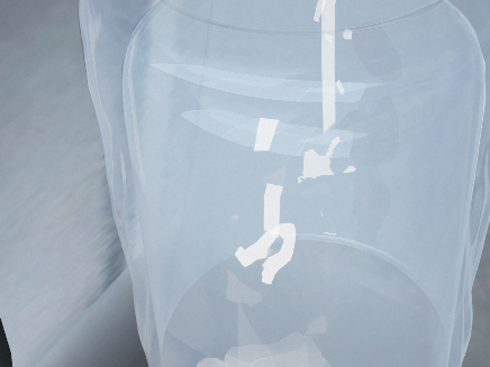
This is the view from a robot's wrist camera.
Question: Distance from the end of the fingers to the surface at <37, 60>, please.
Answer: 0.06 m

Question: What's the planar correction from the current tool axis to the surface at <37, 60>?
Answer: 0.04 m left, 0.02 m up

